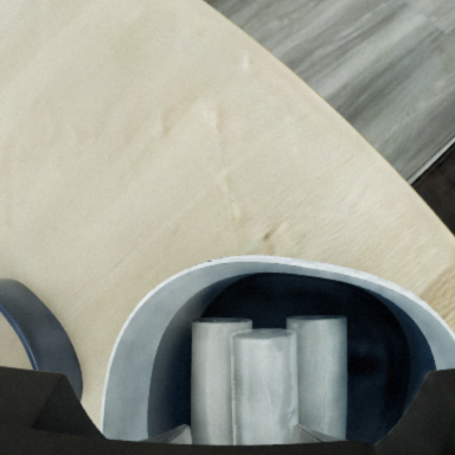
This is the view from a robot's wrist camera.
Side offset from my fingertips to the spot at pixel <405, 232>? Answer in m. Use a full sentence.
To line the gripper up with the spot at pixel <405, 232>, it needs to move 0.096 metres to the right.
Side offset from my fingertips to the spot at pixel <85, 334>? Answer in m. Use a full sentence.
To line the gripper up with the spot at pixel <85, 334>, it needs to move 0.104 metres to the left.
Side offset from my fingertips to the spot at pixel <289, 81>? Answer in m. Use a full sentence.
To line the gripper up with the spot at pixel <289, 81>, it needs to move 0.033 metres to the right.
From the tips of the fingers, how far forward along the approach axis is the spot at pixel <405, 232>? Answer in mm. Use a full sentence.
Along the tool axis, the spot at pixel <405, 232> sits beyond the tool tip by 93 millimetres.
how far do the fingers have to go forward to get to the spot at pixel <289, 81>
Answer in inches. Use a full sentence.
The spot at pixel <289, 81> lies ahead of the gripper tips, along the gripper axis, by 6.0 inches.
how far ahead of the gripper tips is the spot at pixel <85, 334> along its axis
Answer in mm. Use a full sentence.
The approach depth from the fingertips to the spot at pixel <85, 334> is about 99 millimetres.
